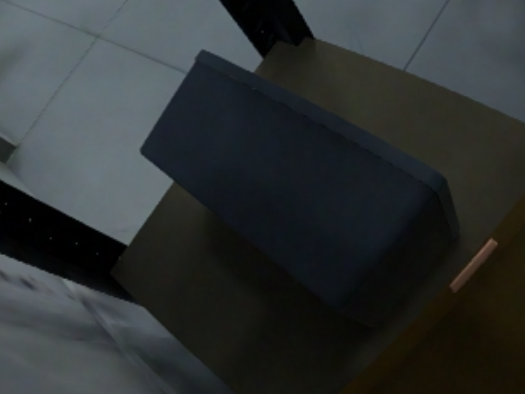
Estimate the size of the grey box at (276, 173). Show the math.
Physical size: about 22.2 cm
Edge pixels: (165, 107), (429, 266)
Size in pixels = sqrt((429 - 165)^2 + (266 - 107)^2) = 308 px
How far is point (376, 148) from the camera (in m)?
0.281
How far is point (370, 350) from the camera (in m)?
0.342
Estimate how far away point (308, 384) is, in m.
0.354
